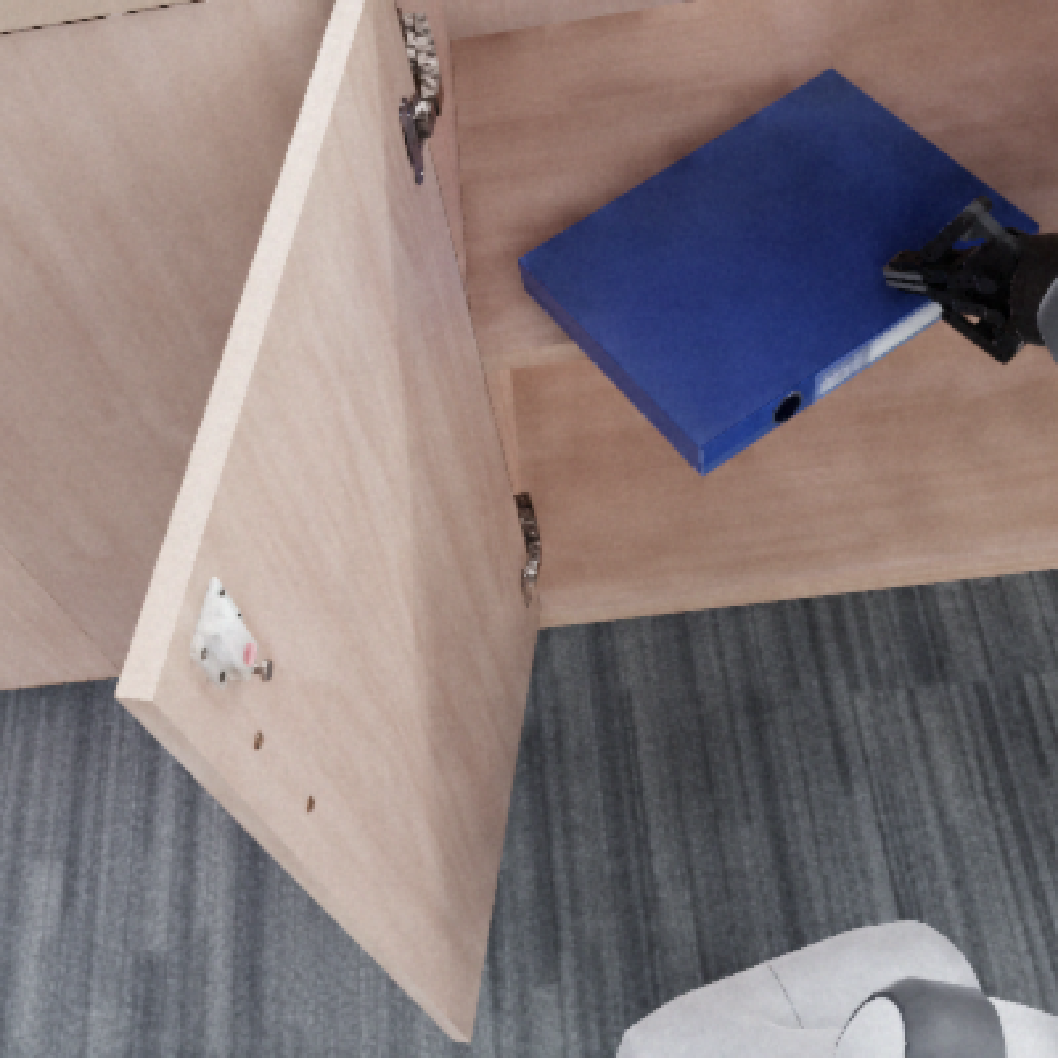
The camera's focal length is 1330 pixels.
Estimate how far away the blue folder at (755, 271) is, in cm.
107.9
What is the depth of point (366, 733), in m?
0.811
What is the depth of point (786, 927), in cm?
127.5
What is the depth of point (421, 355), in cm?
87.2
